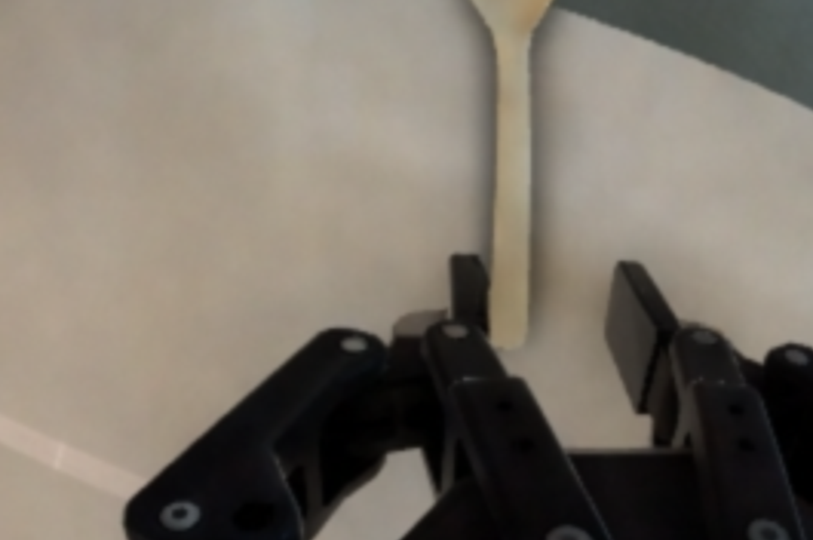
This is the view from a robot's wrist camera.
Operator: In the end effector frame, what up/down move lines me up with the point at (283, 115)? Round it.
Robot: Shift 0.03 m up to line up.
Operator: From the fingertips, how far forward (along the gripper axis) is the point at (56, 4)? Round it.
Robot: 0.09 m forward.
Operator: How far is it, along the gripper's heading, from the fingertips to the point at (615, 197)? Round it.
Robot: Close to 0.05 m.
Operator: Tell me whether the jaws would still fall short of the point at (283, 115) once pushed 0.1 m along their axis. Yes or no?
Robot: no
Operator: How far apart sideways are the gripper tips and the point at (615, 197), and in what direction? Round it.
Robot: About 0.03 m to the right, I think.
